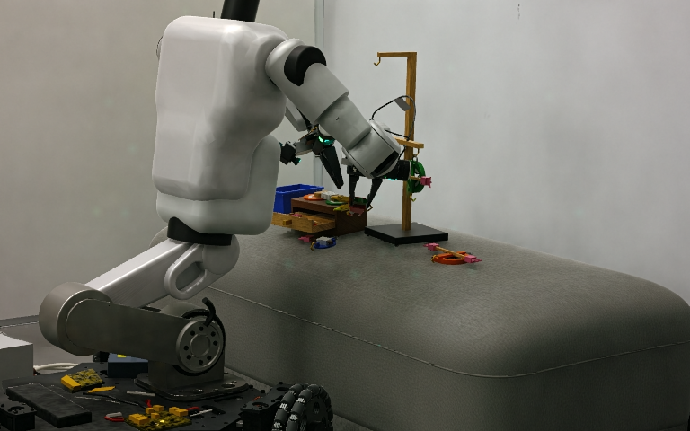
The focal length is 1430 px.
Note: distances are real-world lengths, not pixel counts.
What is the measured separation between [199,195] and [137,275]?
0.182 metres

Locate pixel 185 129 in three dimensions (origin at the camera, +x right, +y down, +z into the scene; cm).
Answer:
(-28.7, -15.4, 257.1)

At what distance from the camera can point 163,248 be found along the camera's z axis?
2612 mm

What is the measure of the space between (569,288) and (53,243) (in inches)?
53.94

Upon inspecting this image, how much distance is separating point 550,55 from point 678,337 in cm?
76.9

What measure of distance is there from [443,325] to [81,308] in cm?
62.9

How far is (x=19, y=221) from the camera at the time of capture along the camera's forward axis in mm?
3346

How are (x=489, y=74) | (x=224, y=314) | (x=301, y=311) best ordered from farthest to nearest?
(x=489, y=74), (x=224, y=314), (x=301, y=311)

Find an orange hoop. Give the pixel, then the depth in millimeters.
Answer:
[469,259], 2680 millimeters

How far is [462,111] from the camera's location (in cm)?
338.0

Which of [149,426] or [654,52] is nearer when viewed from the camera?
[149,426]

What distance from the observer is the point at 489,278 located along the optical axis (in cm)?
261.7

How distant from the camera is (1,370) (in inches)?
108.74

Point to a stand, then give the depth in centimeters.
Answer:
(421,233), 287.6 centimeters

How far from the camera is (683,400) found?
268.8 centimetres

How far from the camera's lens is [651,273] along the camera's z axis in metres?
2.943

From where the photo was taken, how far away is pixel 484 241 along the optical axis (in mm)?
2957

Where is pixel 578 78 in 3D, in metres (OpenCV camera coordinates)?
(0.501, -0.294, 3.066)

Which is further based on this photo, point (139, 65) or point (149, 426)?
point (139, 65)
